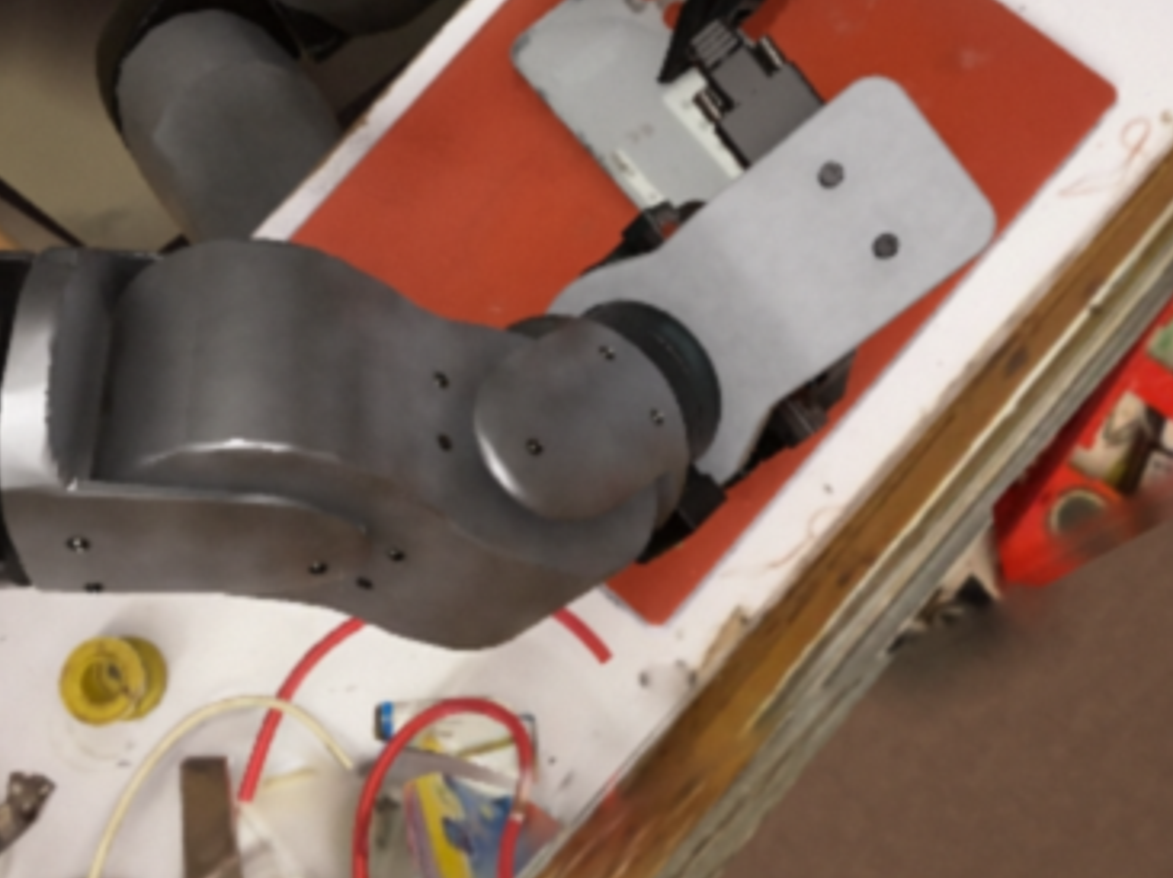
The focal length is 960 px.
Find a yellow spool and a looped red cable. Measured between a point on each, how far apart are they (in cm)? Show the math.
Yellow spool: pixel (129, 693), depth ≈ 33.6 cm
Looped red cable: pixel (402, 738), depth ≈ 32.0 cm
Gap in the image plane ≈ 9.9 cm
Depth gap = 33.6 - 32.0 = 1.6 cm
Total distance = sqrt(gap in the image plane^2 + depth gap^2) = sqrt(9.9^2 + 1.6^2) = 10.0 cm
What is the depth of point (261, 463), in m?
0.15
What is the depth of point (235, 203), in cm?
45.8
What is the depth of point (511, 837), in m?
0.32
